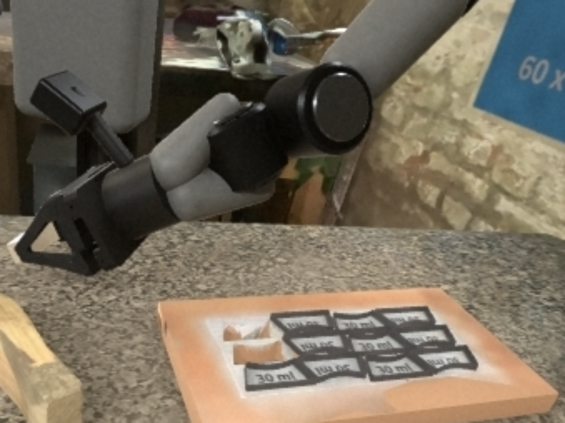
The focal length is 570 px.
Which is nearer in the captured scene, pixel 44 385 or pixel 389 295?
pixel 44 385

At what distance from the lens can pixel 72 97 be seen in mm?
396

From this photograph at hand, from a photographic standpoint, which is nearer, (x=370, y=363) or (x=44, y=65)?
(x=370, y=363)

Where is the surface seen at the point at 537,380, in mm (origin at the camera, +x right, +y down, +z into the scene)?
(183, 124, 435)

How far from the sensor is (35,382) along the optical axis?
29.3 cm

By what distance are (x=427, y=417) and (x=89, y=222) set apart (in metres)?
0.266

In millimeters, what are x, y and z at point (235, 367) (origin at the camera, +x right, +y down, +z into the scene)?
(-31, 106, 377)

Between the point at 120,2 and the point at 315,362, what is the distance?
1.566ft

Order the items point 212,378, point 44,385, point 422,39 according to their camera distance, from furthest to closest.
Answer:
point 422,39 → point 212,378 → point 44,385

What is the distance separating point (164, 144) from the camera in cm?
40.7

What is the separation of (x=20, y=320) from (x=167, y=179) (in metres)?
0.140

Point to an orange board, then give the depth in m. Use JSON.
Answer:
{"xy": [364, 378], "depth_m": 0.395}

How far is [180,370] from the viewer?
36.8cm

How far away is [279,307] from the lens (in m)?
0.457

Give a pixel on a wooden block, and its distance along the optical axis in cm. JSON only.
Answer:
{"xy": [42, 405], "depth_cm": 28.6}

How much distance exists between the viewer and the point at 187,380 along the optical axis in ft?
1.164

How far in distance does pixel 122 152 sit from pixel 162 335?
0.142 meters

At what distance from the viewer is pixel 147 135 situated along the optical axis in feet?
2.957

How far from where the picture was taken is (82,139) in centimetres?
84.5
